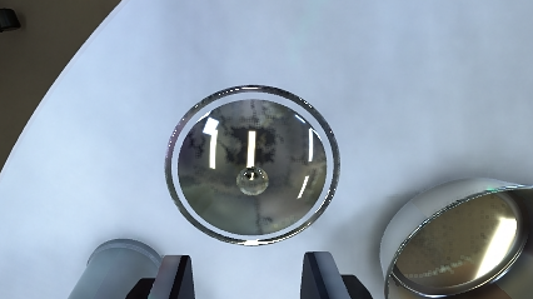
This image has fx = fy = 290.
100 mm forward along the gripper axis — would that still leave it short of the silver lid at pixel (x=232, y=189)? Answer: no
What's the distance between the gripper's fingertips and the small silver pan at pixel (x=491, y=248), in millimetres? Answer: 166 mm
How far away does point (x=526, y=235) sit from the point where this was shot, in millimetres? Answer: 164 mm
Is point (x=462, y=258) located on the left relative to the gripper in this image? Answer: no
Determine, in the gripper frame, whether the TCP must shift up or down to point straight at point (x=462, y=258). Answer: down
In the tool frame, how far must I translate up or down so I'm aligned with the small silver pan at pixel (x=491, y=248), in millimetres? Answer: down 48 mm
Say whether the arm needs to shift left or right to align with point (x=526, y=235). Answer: right
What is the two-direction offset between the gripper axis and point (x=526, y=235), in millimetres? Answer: right 158 mm, down 39 mm
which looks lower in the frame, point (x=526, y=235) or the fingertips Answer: the fingertips
